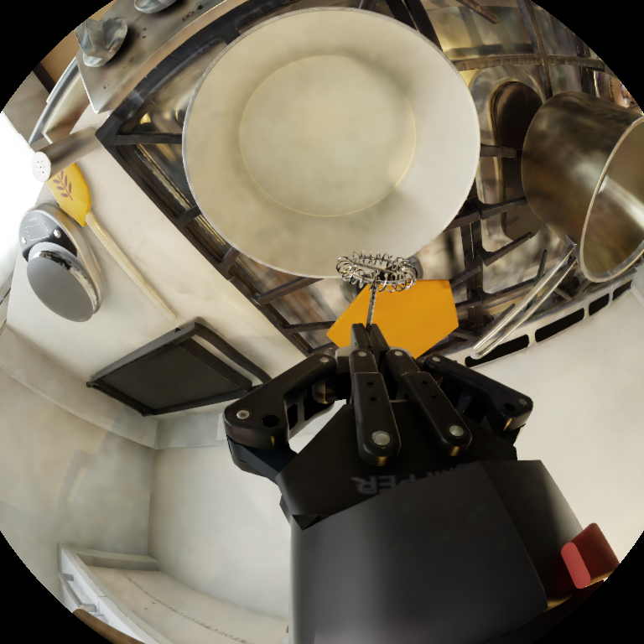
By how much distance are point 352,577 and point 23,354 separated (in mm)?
903

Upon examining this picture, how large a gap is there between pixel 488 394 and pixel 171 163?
316mm

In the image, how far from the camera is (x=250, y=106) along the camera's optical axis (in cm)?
13.9

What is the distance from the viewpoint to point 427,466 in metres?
0.066

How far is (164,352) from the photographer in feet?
1.391

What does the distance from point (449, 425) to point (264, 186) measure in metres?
0.205

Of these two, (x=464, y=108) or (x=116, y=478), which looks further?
(x=116, y=478)

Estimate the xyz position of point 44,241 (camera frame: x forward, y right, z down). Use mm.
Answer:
(204, -379, -109)

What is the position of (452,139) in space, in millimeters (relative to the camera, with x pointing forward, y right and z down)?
(135, 89, -124)

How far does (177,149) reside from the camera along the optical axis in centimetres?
20.2

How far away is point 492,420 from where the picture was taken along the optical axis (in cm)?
8.7

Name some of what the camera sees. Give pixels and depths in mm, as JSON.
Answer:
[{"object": "coil whisk", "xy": [372, 300], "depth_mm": 142}, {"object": "spatula", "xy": [66, 186], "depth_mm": 176}, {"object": "silver kitchen scale", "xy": [75, 277], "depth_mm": 242}, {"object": "white bowl", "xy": [288, 103], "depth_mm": 141}, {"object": "black tray", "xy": [180, 366], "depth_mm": 460}, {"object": "silver pot", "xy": [577, 173], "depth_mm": 102}]

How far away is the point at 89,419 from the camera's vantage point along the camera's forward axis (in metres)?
0.537

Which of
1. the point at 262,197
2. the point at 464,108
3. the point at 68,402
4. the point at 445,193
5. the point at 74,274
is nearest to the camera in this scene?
the point at 464,108

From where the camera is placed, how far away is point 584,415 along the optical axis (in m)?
0.293

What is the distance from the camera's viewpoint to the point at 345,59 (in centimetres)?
11.6

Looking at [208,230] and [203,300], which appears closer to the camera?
[208,230]

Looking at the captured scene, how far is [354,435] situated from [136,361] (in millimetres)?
540
